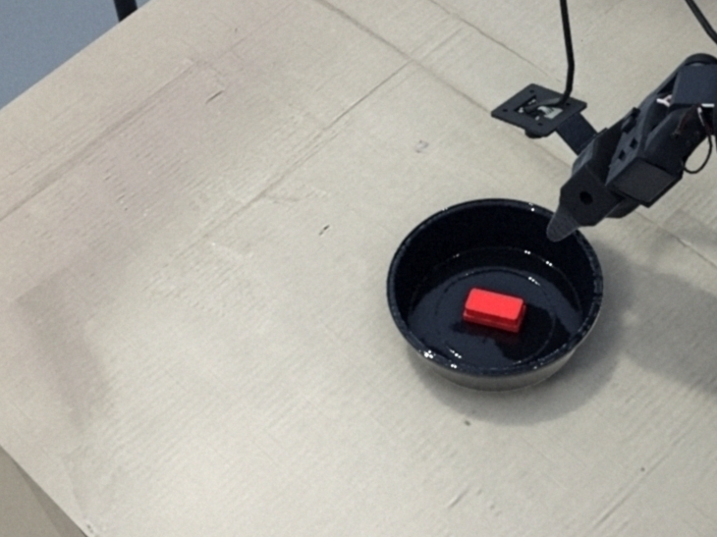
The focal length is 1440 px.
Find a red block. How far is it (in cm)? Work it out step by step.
Pixel: (504, 316)
Opposite edges: (465, 303), (523, 316)
Size in the image = √((523 − 465)² + (316 − 303)²) = 59 px
True size ≈ 4.0 cm
Depth = focal length × true size / size in the image = 1440 × 4.0 / 59 = 97.6 cm
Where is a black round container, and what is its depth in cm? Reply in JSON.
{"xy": [417, 294], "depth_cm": 101.2}
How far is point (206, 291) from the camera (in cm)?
103.9
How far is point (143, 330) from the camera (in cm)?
102.7
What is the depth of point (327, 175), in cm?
108.5
